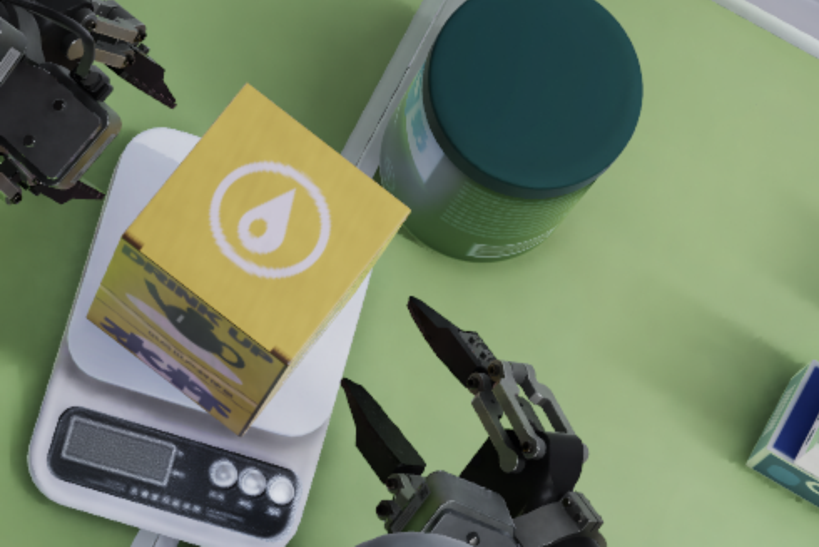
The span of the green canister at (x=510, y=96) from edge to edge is 0.10 meters.
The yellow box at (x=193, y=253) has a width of 0.10 meters.
